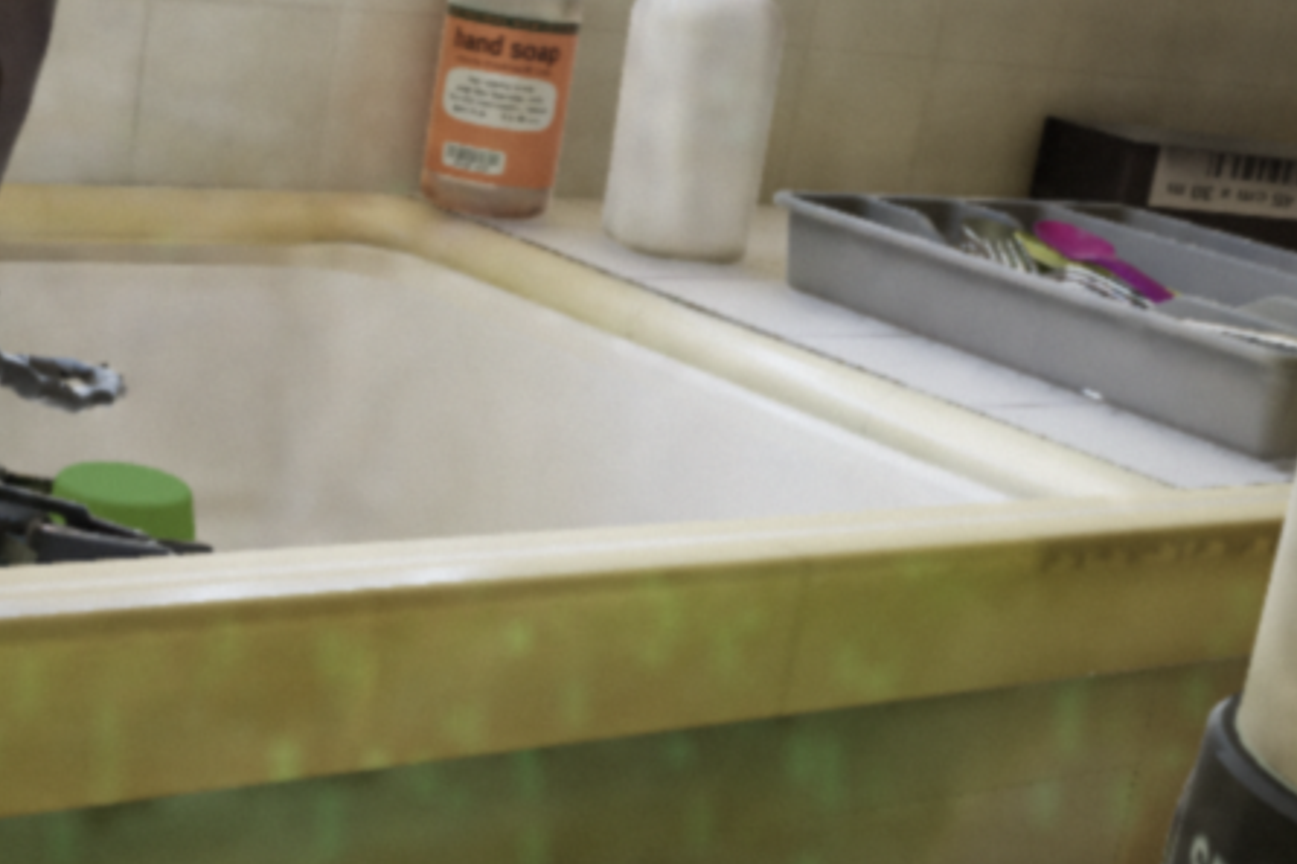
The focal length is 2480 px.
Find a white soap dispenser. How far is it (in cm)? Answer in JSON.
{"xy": [705, 53], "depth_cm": 118.7}
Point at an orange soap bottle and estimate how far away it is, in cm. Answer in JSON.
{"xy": [501, 167], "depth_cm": 124.7}
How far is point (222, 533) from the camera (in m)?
1.22
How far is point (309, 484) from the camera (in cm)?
124.0
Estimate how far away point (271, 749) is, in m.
0.62
